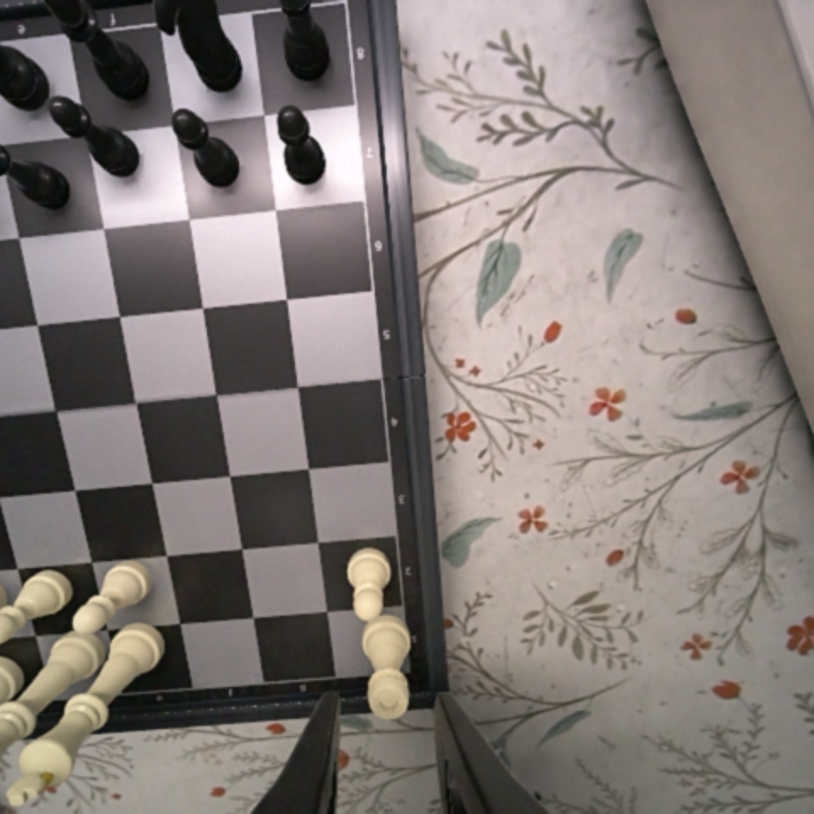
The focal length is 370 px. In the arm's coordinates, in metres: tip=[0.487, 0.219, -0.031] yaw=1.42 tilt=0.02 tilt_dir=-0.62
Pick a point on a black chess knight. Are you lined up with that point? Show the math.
Black chess knight: pixel (195, 34)
Going straight down, the gripper lands at: (386, 693)
Gap right in the picture ~ -0.050 m
Gap up in the picture ~ 0.181 m
Picture right, in the arm's axes = (cos(yaw), sin(yaw)) = (cos(1.42), sin(1.42)) = (0.150, 0.989)
Picture up, in the arm's axes = (-sin(yaw), cos(yaw)) = (-0.989, 0.150)
Move = gap right * picture right + gap up * picture up = -0.050 * (0.150, 0.989) + 0.181 * (-0.989, 0.150) = (-0.187, -0.022) m
Target = tip + move = (0.487, 0.219) + (-0.187, -0.022) = (0.300, 0.197) m
Length of the move = sqrt((-0.187)**2 + (-0.022)**2) = 0.188 m
Lined up (within 0.02 m)? 0.188 >= 0.02, so no
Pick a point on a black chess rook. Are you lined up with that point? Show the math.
Black chess rook: pixel (311, 41)
Going straight down, the gripper lands at: (386, 693)
Gap right in the picture ~ -0.021 m
Gap up in the picture ~ 0.184 m
Picture right, in the arm's axes = (cos(yaw), sin(yaw)) = (cos(1.42), sin(1.42)) = (0.150, 0.989)
Picture up, in the arm's axes = (-sin(yaw), cos(yaw)) = (-0.989, 0.150)
Move = gap right * picture right + gap up * picture up = -0.021 * (0.150, 0.989) + 0.184 * (-0.989, 0.150) = (-0.185, 0.007) m
Target = tip + move = (0.487, 0.219) + (-0.185, 0.007) = (0.302, 0.226) m
Length of the move = sqrt((-0.185)**2 + 0.007**2) = 0.185 m
Lined up (within 0.02 m)? 0.185 >= 0.02, so no
